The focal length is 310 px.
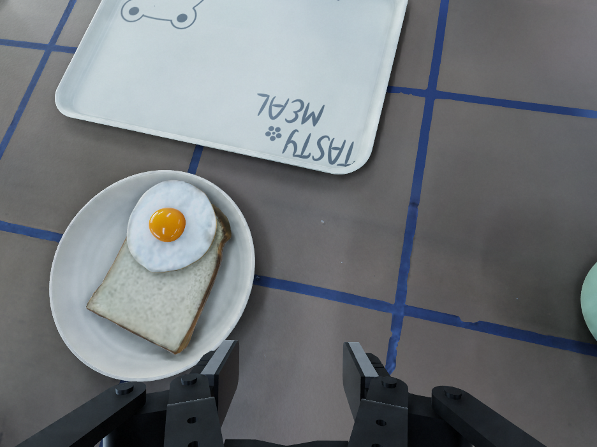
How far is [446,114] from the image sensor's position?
13.44 inches

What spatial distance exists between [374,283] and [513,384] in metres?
0.144

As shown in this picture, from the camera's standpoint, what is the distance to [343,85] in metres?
0.356

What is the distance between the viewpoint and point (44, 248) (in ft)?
1.093

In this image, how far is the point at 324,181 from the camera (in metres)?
0.330

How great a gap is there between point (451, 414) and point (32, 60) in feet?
1.876

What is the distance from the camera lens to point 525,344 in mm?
274

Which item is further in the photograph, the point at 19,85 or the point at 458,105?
the point at 19,85

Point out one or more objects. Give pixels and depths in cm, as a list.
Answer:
- bread slice (134, 298): 29.1 cm

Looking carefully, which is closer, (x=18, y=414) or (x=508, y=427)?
(x=508, y=427)

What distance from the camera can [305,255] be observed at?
1.018 ft

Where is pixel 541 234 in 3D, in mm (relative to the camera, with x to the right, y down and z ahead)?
(234, 11, 299)

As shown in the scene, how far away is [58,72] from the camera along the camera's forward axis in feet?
1.305

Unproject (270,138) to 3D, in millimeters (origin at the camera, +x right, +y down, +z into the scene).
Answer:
(-31, -94, 345)

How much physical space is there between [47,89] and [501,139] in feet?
1.775

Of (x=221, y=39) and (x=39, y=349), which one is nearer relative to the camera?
(x=39, y=349)

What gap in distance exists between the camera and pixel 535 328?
0.277 m

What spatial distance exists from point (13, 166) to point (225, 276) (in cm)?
29.7
